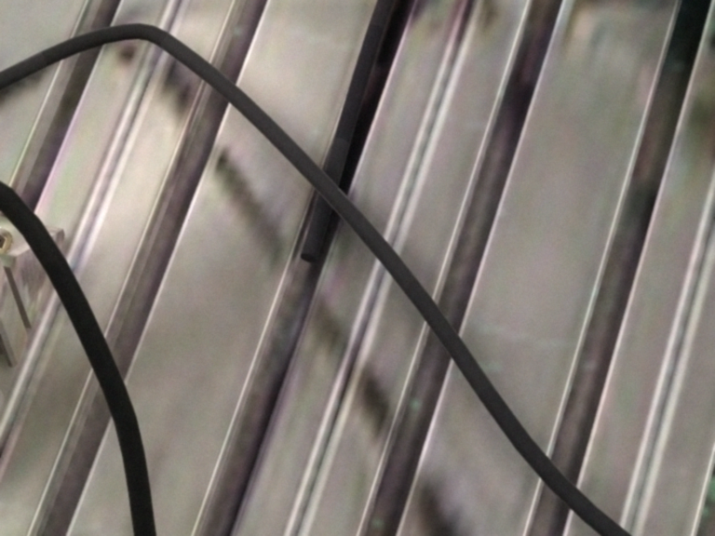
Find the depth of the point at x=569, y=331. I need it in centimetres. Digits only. 64.7
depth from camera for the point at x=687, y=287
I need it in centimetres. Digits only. 65.2
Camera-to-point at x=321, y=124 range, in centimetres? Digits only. 68.2
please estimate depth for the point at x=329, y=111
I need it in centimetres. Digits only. 68.3
